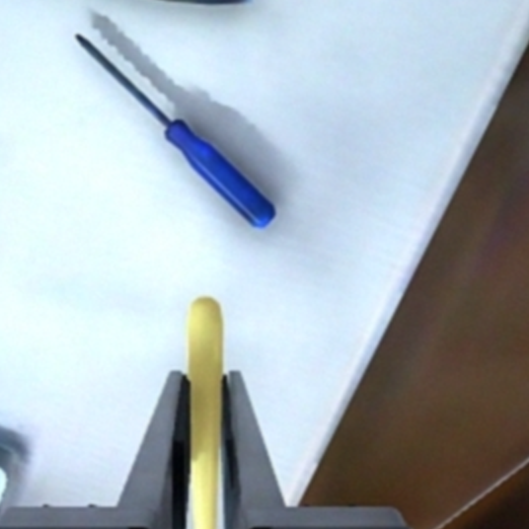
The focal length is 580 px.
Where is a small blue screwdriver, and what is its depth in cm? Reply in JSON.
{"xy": [246, 201], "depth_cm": 20.8}
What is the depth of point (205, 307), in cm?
17.7
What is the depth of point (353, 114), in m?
0.215
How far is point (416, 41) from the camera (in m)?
0.212
